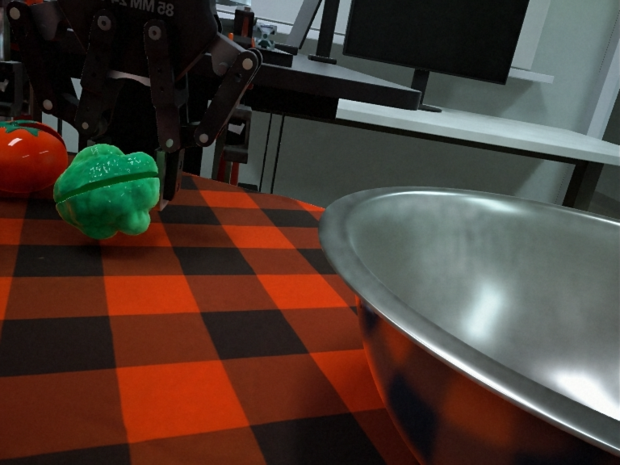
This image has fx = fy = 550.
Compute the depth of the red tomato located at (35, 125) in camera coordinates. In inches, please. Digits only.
14.0

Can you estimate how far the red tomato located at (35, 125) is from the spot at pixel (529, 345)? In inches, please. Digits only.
12.7

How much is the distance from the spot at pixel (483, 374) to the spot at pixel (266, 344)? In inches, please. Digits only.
5.9

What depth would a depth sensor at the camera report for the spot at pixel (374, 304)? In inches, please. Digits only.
4.7

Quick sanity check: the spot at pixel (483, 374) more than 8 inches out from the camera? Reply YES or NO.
NO.

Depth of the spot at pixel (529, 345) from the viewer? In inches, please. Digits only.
9.8

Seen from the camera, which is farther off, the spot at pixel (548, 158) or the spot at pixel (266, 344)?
spot at pixel (548, 158)

